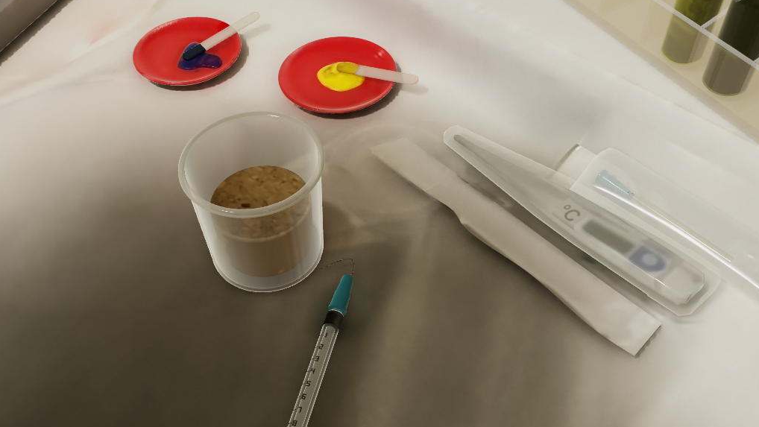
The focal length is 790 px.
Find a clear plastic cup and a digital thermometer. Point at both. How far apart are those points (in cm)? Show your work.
Clear plastic cup: pixel (278, 241), depth ≈ 30.8 cm
Digital thermometer: pixel (613, 226), depth ≈ 32.8 cm
Difference in the image plane ≈ 13.8 cm
Depth difference = 32.8 - 30.8 = 2.0 cm
Straight-line distance = sqrt(difference in the image plane^2 + depth difference^2) = sqrt(13.8^2 + 2.0^2) = 13.9 cm
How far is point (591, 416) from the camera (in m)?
0.288
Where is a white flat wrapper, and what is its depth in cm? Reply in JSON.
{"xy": [631, 327], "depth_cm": 30.8}
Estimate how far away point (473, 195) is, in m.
0.354
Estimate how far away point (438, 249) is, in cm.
34.3
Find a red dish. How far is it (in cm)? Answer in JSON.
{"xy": [303, 77], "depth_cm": 41.9}
